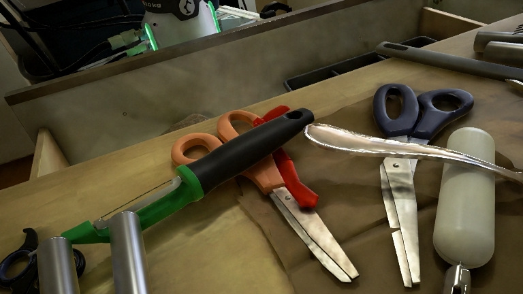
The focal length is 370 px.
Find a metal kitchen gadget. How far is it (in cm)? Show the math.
Position in the image: (129, 263)
Endpoints: (111, 255), (145, 251)
Size in the image = √((145 − 111)² + (255 − 251)²) = 34 px
Actual size ≈ 1.8 cm
Depth = focal length × actual size / size in the image = 370 × 1.8 / 34 = 19.6 cm
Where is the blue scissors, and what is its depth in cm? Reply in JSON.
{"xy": [412, 106], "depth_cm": 30.4}
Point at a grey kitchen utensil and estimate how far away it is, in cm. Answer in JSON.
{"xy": [417, 55], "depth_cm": 38.1}
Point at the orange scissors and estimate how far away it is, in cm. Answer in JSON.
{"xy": [324, 251], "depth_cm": 21.0}
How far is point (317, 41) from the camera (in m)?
0.719
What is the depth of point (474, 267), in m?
0.188
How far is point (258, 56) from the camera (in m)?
0.688
